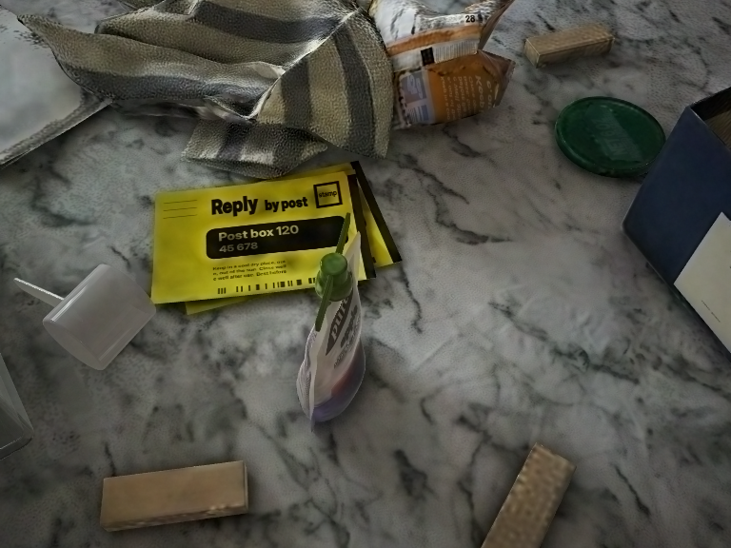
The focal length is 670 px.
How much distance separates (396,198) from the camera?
0.51 metres

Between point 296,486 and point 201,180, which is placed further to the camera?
point 201,180

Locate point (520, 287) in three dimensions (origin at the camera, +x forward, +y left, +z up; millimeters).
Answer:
(464, -106, -9)

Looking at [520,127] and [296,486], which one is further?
[520,127]

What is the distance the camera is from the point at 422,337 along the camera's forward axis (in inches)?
17.33

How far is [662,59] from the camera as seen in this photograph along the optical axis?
24.07 inches

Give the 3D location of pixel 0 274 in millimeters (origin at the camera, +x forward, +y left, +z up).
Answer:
(461, 250, 0)

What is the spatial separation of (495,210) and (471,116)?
0.337 ft

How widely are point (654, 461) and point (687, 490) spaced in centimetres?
2.2

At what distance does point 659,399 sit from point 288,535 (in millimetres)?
239

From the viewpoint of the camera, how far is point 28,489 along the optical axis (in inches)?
14.90

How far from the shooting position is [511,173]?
1.725ft

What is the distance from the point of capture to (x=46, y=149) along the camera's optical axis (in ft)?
1.74

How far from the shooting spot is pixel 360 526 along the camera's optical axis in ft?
1.22

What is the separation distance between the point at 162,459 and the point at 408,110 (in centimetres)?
30.9

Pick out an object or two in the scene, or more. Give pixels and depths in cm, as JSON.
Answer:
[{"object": "wooden block", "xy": [540, 493], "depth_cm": 36.8}, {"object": "small translucent container", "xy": [123, 306], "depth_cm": 40.4}, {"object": "puree pouch", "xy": [342, 351], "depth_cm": 35.6}, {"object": "green round lid", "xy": [605, 144], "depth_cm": 53.7}, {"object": "cloth", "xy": [355, 70], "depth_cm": 50.0}, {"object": "yellow envelope", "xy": [388, 253], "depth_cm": 47.6}]

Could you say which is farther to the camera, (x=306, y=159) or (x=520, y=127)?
(x=520, y=127)

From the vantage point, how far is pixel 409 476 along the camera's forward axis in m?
0.39
